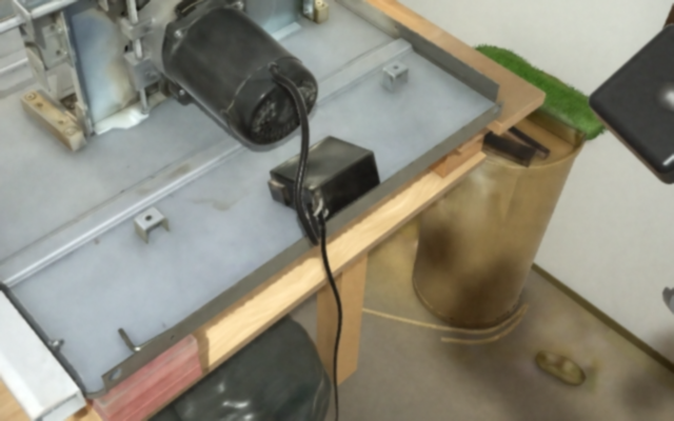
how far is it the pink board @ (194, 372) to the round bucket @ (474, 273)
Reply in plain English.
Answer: The estimated distance from the round bucket @ (474, 273) to the pink board @ (194, 372) is 40.5 inches.
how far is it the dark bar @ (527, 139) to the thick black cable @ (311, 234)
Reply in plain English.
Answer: The estimated distance from the thick black cable @ (311, 234) to the dark bar @ (527, 139) is 32.6 inches.
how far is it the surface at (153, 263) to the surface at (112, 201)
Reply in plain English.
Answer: The estimated distance from the surface at (112, 201) to the surface at (153, 263) is 3.9 inches.
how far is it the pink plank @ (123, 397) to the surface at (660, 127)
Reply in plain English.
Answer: The estimated distance from the surface at (660, 127) to the pink plank @ (123, 397) is 21.5 inches.
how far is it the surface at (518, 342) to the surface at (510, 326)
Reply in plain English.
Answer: The estimated distance from the surface at (510, 326) to the surface at (518, 342) is 1.6 inches.
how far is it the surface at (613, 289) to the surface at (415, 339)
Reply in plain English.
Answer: The estimated distance from the surface at (415, 339) to the surface at (613, 289) is 18.4 inches.
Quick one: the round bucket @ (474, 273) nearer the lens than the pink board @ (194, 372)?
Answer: no
